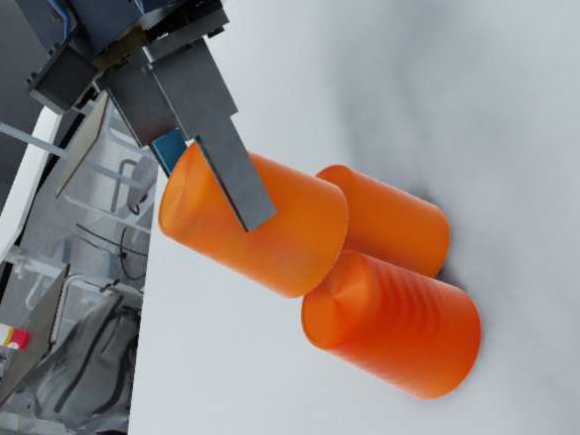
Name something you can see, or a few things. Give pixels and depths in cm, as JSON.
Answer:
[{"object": "orange cup", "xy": [414, 344], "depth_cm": 29.6}]

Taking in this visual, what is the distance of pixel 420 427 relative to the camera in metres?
0.325

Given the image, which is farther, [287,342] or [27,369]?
[27,369]

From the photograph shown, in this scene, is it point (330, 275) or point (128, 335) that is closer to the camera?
point (330, 275)

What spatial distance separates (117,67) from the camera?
0.301m

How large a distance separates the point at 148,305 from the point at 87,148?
143.5 cm

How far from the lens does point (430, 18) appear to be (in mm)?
479

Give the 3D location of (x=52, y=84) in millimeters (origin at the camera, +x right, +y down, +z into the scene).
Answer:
(-99, -56, 239)

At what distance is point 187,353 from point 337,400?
0.246 meters

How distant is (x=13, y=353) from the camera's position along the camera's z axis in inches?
64.57

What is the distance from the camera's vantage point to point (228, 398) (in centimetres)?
49.6

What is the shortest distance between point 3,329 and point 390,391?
1.443 meters

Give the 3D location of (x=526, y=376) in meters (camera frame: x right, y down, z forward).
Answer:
(0.115, 0.078, 0.288)

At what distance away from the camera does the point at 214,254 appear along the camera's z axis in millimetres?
282

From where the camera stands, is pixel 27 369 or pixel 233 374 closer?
pixel 233 374

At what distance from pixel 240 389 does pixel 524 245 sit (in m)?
0.271

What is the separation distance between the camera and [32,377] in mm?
1540

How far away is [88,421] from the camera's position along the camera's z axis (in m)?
1.423
